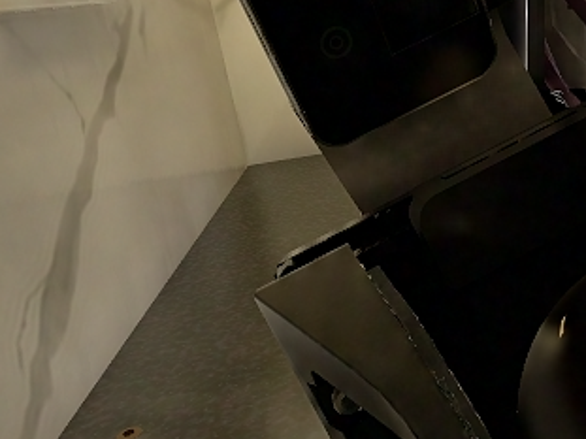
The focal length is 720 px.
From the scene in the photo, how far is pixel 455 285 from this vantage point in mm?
147

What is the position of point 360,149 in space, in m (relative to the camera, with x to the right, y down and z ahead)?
(0.016, -0.016, 0.168)

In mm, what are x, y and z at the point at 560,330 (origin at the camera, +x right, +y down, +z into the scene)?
(36, 15, 94)

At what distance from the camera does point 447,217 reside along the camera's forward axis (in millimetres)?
145

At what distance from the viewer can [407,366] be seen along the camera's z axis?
4.18 inches

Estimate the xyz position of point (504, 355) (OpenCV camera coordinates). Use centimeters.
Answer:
(4.6, 3.0, 15.4)

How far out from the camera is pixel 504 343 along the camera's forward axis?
15.4 cm

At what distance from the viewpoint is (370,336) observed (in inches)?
4.52

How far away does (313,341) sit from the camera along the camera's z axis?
0.399 feet

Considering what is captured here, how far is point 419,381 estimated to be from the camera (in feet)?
0.34

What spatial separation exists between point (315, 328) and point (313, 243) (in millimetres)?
45

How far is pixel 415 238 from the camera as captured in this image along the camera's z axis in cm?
15.8

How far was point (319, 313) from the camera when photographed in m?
0.13
